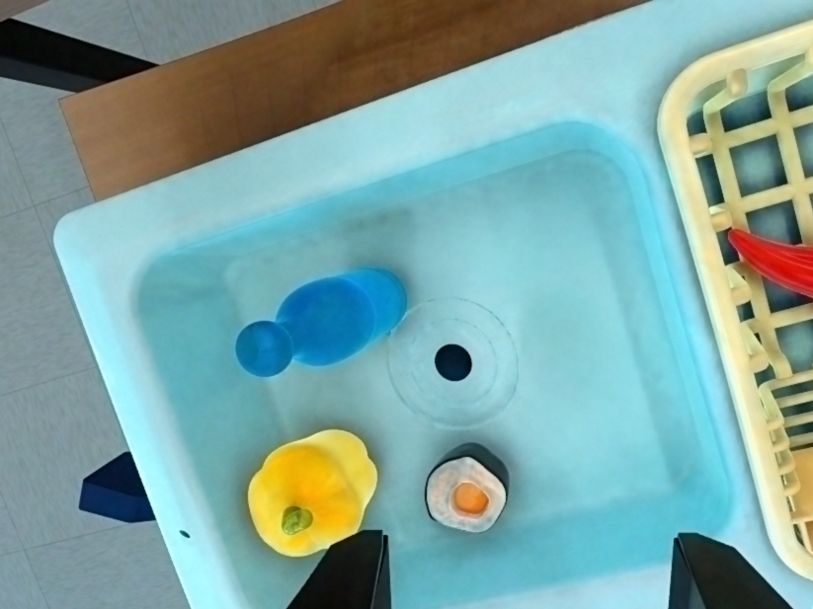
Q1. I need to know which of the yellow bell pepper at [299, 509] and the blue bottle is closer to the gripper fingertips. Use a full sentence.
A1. When the yellow bell pepper at [299, 509] and the blue bottle are compared by distance to the fingertips, the closer is the blue bottle.

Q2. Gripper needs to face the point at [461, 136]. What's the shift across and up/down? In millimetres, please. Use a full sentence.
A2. To face the point at [461, 136] head-on, the hand should translate 18 mm left and 86 mm up.

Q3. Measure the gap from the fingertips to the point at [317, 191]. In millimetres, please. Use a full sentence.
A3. The point at [317, 191] sits 161 mm from the gripper's fingertips.

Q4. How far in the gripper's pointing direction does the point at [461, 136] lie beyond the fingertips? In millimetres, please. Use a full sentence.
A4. Depth-wise, along the approach, the point at [461, 136] lies in front of the fingers by 122 mm.

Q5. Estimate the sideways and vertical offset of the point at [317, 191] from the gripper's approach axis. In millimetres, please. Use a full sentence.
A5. The sideways and vertical offset from the gripper's axis to the point at [317, 191] is 71 mm left and 67 mm up.

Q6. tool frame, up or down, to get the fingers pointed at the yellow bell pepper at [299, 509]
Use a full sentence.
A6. To aim directly at the yellow bell pepper at [299, 509], the end effector must shift, in its own frame, down.

